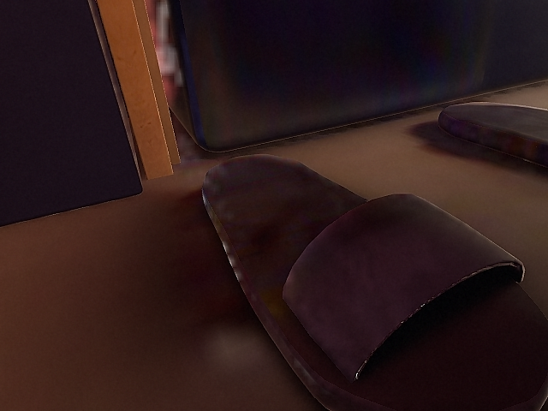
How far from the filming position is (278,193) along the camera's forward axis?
0.774ft

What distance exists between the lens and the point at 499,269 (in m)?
0.156

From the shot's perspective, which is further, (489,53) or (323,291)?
(489,53)

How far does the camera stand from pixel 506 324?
0.422 ft

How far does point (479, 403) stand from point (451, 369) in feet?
0.039

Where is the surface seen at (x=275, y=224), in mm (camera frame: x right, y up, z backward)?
(1, -11, -201)

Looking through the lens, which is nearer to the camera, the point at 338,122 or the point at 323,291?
the point at 323,291

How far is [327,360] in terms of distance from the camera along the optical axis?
0.396ft

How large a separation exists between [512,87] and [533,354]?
52.0 centimetres

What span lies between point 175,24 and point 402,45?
240 mm

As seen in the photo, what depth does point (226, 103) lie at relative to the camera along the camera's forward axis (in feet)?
1.059

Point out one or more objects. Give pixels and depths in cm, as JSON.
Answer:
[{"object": "slipper", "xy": [461, 119], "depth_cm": 34.4}]

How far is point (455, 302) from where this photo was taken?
0.140m

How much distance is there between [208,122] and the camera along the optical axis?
32.8cm

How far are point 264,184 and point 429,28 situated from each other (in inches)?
11.40

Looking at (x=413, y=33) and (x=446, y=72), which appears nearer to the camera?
(x=413, y=33)

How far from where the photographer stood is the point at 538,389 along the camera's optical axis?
107 millimetres

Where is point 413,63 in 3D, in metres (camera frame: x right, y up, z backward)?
(0.161, 0.163, -0.393)
